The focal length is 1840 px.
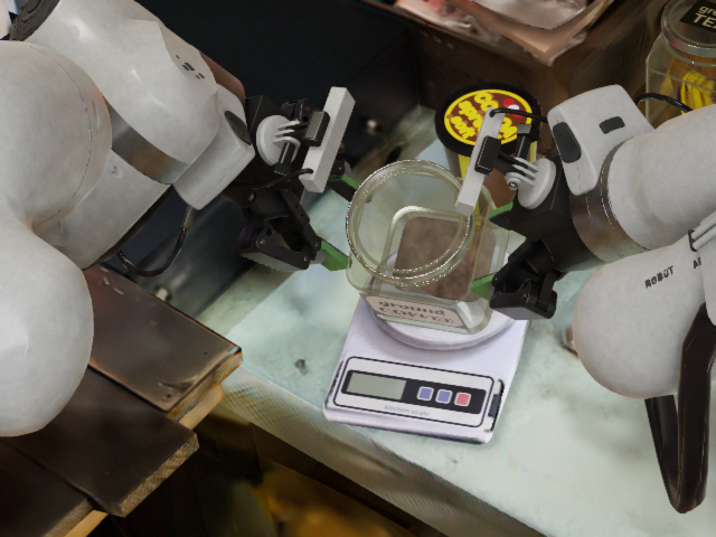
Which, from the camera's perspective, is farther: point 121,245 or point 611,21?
point 611,21

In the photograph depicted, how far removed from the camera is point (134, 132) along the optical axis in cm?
126.1

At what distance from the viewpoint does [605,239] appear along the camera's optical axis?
131.2cm

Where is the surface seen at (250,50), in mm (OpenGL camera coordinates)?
(-103, 209, -1759)

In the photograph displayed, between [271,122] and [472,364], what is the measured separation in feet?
0.98

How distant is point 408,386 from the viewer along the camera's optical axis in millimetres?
1550

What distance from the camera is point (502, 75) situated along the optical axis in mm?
1731

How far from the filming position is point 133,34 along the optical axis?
129.6 centimetres

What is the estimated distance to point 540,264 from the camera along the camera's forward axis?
55.09 inches

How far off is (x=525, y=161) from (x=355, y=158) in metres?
0.44

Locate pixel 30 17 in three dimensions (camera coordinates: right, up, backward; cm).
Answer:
(-23.5, 18.0, -131.6)

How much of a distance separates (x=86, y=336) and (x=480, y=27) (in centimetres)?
87.7

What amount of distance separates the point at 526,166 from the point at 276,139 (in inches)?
7.60

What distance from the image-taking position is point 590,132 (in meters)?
1.32

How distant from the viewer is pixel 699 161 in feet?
3.96

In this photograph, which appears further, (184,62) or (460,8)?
(460,8)

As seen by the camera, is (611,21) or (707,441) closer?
(707,441)
